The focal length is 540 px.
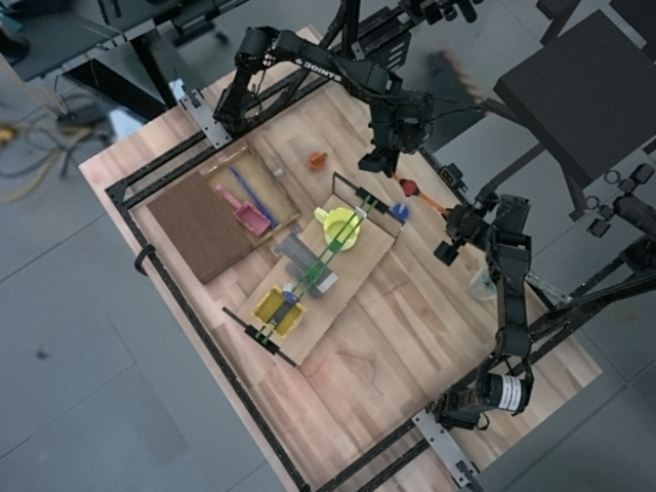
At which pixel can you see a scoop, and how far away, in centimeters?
(249, 212), 140.4 centimeters

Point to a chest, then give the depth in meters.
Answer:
[194,207], 1.354 meters

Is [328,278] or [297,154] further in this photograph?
[297,154]

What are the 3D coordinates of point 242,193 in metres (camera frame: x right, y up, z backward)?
(-0.226, 0.139, -1.420)

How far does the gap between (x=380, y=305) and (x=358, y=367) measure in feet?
0.532

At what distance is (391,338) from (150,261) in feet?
2.109

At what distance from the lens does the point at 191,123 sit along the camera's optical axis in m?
1.479

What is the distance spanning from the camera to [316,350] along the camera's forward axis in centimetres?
132.6

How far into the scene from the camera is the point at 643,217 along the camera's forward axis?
46.25 inches

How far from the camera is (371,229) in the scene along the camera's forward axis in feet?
4.465

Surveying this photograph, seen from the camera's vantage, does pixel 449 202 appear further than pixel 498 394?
Yes

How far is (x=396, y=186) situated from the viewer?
1436 millimetres

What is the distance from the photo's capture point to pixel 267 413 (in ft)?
4.224

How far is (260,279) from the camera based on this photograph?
4.495 ft

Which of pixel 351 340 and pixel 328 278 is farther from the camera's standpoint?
pixel 351 340

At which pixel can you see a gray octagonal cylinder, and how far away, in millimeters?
[295,250], 1222 millimeters

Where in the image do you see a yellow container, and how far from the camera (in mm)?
(283, 328), 1126 mm

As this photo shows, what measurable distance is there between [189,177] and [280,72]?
413mm

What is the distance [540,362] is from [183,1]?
1336 mm

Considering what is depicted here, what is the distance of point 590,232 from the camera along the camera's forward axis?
3.965ft

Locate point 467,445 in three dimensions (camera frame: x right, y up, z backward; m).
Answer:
(0.331, -0.471, -1.271)
